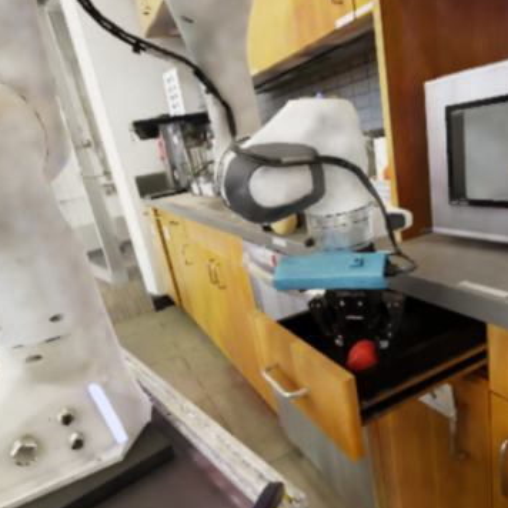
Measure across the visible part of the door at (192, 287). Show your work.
Real size ~ 56.9 cm
Endpoints: (179, 234), (204, 330)
Apparent size = sqrt((204 - 179)**2 + (330 - 234)**2) = 99 px
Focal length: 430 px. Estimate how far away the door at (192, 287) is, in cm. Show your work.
Distance from the camera = focal length * real size / apparent size = 430 * 56.9 / 99 = 247.1 cm
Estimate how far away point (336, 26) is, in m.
1.113
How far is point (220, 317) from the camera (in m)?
2.043
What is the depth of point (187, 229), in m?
2.107
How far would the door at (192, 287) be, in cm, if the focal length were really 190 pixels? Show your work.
Distance from the camera = focal length * real size / apparent size = 190 * 56.9 / 99 = 109.2 cm
